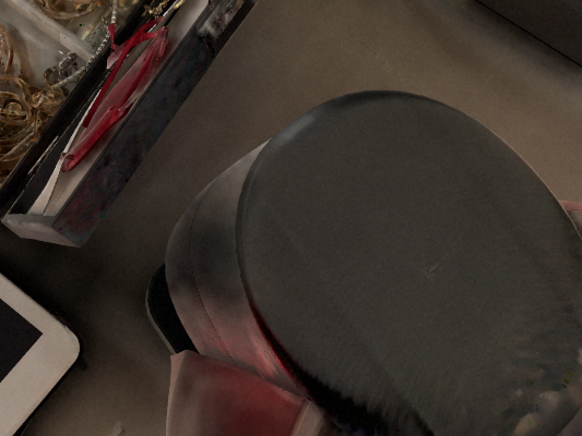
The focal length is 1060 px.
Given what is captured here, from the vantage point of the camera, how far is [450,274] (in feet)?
0.87

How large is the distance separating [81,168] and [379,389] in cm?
24.4

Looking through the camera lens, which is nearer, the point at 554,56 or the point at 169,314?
the point at 169,314

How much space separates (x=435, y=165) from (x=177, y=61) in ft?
0.48

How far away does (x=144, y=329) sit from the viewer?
1.791 feet

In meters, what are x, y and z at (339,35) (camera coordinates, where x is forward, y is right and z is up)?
(0.588, 0.027, 0.101)

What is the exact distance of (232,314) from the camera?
28.9 centimetres

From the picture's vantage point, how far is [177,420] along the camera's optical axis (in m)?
0.38

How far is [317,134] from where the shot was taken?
27.5 centimetres

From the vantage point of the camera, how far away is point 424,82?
593 millimetres

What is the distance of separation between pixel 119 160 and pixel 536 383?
180 millimetres

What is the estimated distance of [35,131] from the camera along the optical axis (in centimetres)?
52.1

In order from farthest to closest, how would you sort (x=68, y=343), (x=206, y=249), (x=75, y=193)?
(x=68, y=343) > (x=75, y=193) > (x=206, y=249)

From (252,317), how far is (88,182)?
0.429 feet

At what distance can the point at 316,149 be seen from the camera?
0.27 m

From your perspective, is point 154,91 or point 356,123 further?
point 154,91

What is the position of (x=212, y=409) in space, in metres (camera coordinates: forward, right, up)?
(0.324, -0.024, -0.059)
